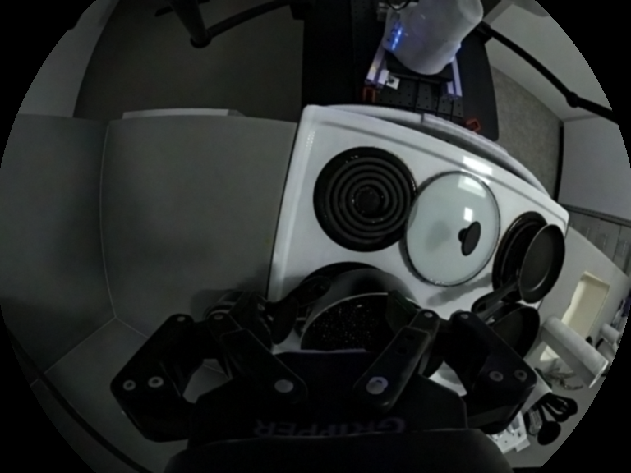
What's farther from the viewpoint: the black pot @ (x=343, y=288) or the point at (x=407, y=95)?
point at (x=407, y=95)

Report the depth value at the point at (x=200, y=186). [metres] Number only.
0.390

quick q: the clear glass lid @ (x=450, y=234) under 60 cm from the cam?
yes

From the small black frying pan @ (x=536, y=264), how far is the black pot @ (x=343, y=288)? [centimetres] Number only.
51.0

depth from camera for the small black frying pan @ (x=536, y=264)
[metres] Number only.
0.358

